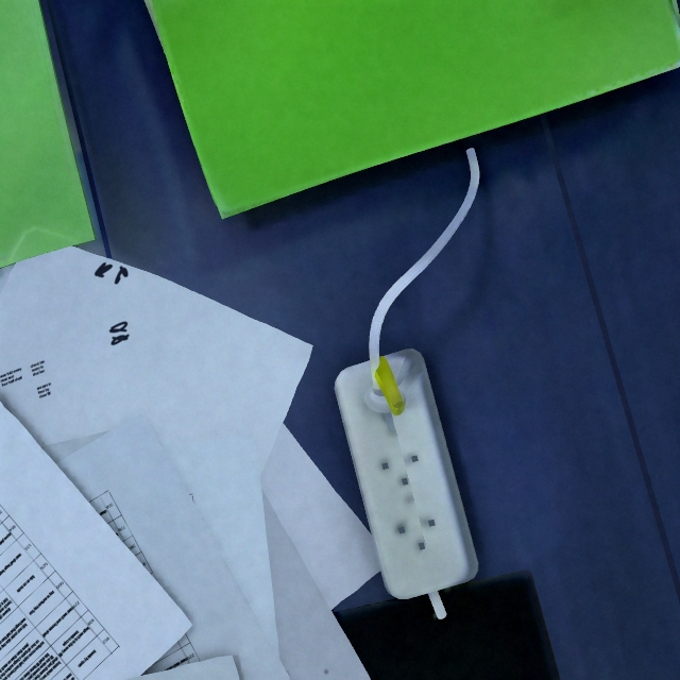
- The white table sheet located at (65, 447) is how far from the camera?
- ~57.0cm.
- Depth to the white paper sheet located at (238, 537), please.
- ~55.2cm.
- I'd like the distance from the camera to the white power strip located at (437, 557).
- ~51.6cm.
